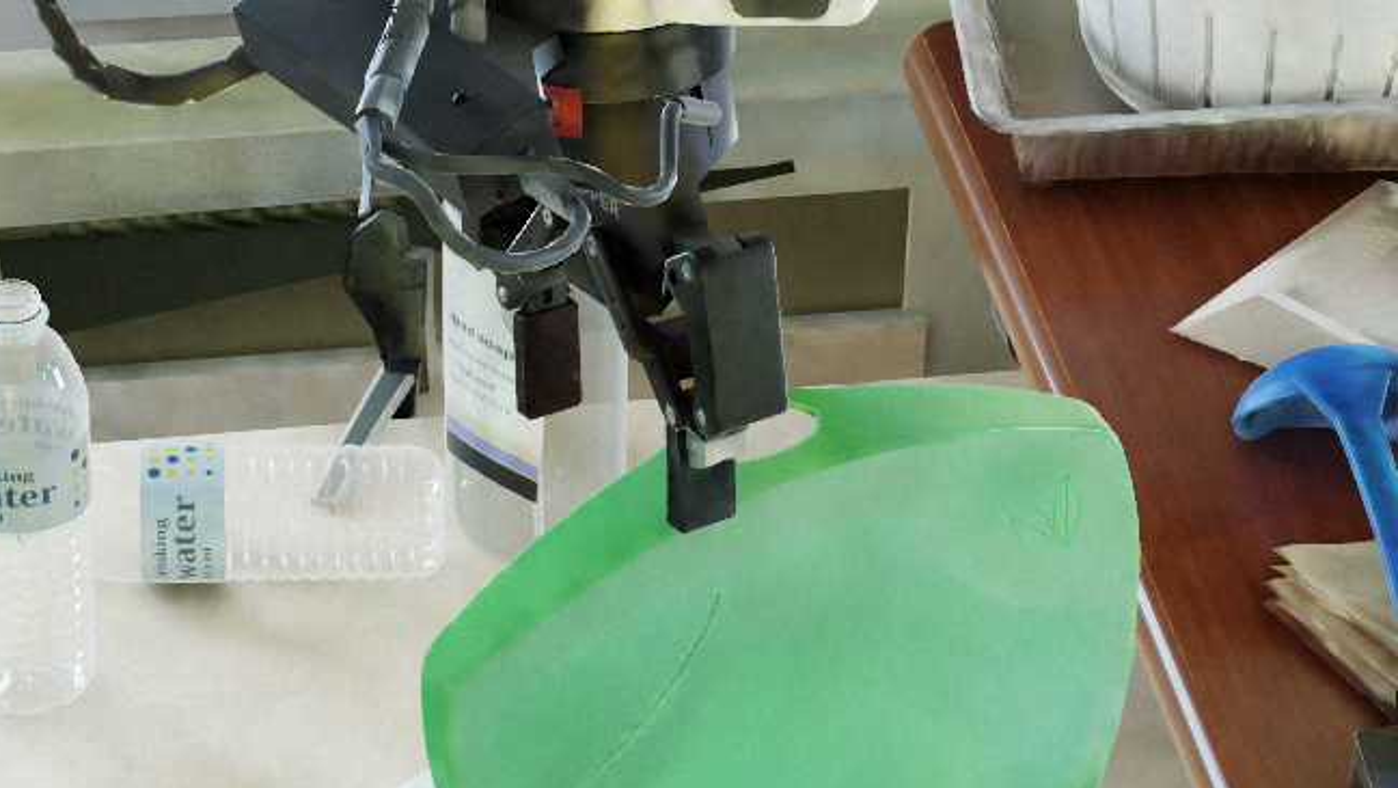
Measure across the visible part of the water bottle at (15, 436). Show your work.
Actual span ≈ 19.3 cm
Opposite edges: (10, 280), (26, 714)
Span in the image = √((26 - 10)² + (714 - 280)²) = 434 px
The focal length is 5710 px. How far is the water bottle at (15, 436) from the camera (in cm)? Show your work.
Depth = focal length · actual span / span in the image = 5710 · 19.3 / 434 = 253.9 cm
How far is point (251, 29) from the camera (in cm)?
173.6
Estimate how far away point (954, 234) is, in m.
3.08
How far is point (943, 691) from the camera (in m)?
1.93
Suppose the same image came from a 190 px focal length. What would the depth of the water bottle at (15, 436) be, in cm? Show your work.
Depth = focal length · actual span / span in the image = 190 · 19.3 / 434 = 8.4 cm
